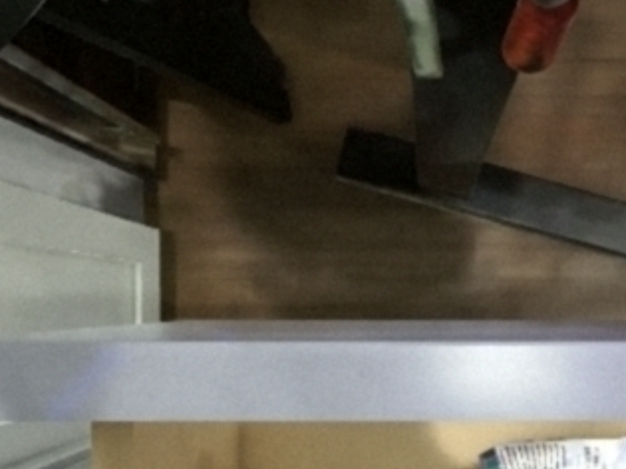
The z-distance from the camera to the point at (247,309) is 1.059 m.
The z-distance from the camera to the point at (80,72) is 0.829 m.
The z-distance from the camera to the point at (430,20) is 0.272 m.
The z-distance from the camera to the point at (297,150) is 1.075 m.
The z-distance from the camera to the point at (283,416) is 0.136 m.
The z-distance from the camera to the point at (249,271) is 1.066 m.
